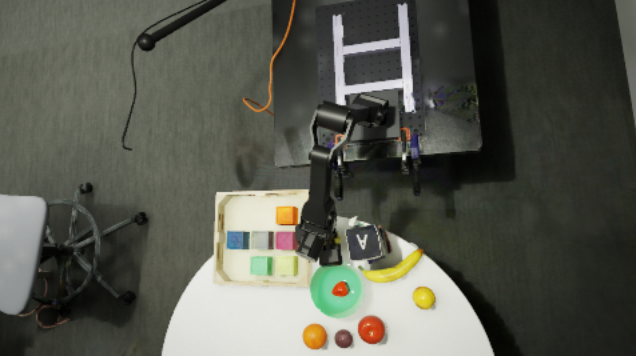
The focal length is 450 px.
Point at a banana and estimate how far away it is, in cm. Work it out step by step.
Location: (390, 275)
Edge pixels: (364, 276), (419, 261)
Size in the image = sqrt((419 - 364)^2 + (276 - 261)^2) = 57 px
Real size: about 15.7 cm
Depth = focal length * real size / size in the image = 450 * 15.7 / 57 = 123.9 cm
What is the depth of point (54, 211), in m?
2.565
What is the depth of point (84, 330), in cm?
239.3
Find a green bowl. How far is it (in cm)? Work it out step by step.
Location: (352, 276)
Edge pixels: (311, 296), (364, 286)
Size in the image = sqrt((364 - 311)^2 + (296 - 286)^2) = 54 px
Real size: about 15.3 cm
Depth = focal length * real size / size in the image = 450 * 15.3 / 54 = 127.5 cm
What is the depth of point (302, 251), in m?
1.074
